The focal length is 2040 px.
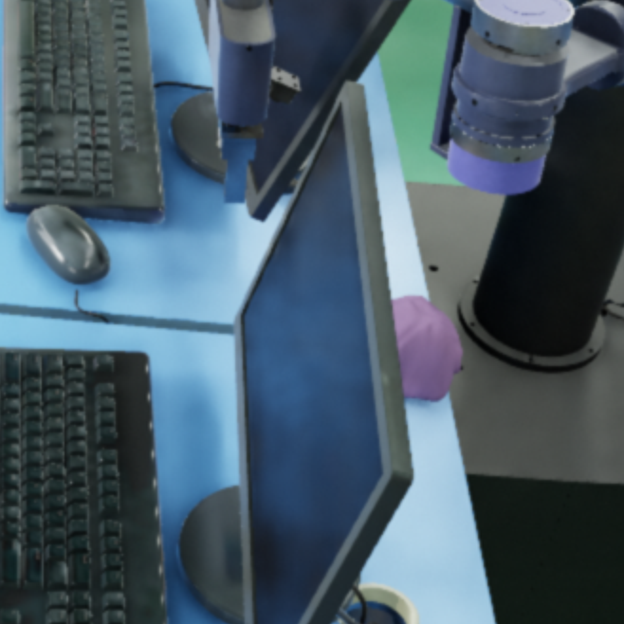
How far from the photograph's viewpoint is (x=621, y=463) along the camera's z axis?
8.054 feet

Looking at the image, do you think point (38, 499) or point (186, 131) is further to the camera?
point (186, 131)

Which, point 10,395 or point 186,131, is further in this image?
point 186,131

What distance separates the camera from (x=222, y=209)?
2108 millimetres

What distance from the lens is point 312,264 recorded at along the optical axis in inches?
65.51

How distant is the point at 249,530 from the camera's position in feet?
5.358

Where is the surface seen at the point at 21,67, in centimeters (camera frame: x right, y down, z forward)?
(-31.3, -26.4, 219.9)

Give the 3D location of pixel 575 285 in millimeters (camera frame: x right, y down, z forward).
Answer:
(322, -32, 2494)

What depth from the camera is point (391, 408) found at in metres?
1.390

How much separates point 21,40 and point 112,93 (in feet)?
0.423

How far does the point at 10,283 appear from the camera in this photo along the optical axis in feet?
6.400

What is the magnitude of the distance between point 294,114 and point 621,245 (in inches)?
26.43

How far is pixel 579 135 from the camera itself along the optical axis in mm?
2364

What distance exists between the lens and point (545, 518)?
2.450m

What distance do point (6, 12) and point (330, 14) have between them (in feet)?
1.625

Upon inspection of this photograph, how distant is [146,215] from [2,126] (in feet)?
0.689
